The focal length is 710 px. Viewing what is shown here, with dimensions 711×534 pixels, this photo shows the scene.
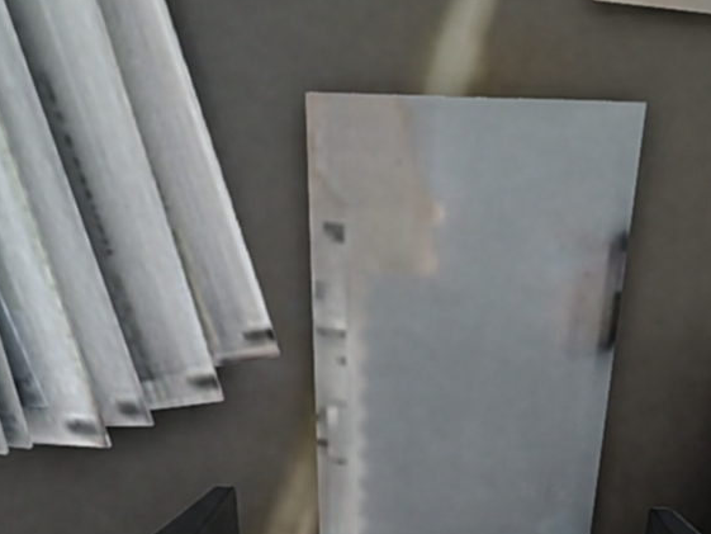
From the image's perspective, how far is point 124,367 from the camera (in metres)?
0.114

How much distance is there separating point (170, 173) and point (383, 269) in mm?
35

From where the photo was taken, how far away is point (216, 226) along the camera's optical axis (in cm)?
11.1

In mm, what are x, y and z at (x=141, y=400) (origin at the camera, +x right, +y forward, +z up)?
(-33, 117, -20)

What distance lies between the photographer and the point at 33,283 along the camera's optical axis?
10.7cm

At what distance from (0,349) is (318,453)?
52 millimetres

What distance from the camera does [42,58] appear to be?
9.7cm

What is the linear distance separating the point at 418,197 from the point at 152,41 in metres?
0.043

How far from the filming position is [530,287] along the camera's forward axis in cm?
10.8

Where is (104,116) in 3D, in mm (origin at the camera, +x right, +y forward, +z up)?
(-34, 100, 21)

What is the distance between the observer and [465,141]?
0.100m

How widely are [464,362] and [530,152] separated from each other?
3.6 centimetres

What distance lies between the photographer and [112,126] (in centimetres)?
10.1

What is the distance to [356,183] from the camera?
104mm

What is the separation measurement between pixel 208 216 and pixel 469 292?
4.2cm

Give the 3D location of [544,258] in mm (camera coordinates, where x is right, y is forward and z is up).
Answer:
(29, 105, 1)

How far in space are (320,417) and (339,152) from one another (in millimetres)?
47

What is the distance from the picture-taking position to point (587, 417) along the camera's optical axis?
0.384 feet
